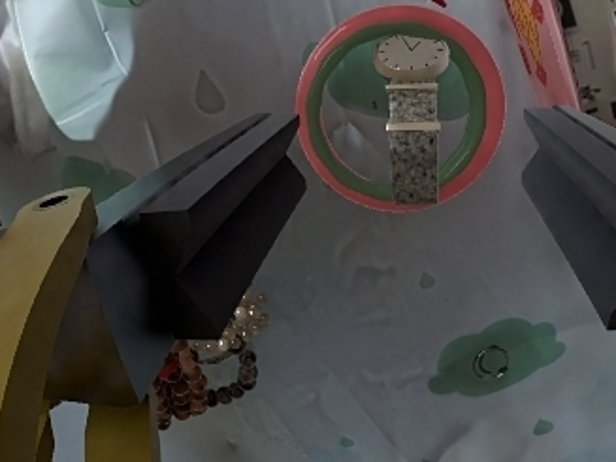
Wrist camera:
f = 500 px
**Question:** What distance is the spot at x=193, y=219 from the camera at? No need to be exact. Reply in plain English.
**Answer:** The spot at x=193, y=219 lies at roughly 0.07 meters from the camera.

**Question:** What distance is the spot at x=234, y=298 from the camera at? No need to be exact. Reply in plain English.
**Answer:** The spot at x=234, y=298 lies at roughly 0.08 meters from the camera.

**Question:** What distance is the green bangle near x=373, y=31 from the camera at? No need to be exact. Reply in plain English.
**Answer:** The green bangle near x=373, y=31 lies at roughly 0.17 meters from the camera.

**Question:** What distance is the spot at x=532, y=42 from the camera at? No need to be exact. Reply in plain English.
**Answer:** The spot at x=532, y=42 lies at roughly 0.18 meters from the camera.

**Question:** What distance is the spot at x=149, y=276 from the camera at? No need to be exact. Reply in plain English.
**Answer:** The spot at x=149, y=276 lies at roughly 0.07 meters from the camera.

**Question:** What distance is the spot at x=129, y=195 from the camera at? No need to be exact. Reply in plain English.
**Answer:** The spot at x=129, y=195 lies at roughly 0.07 meters from the camera.

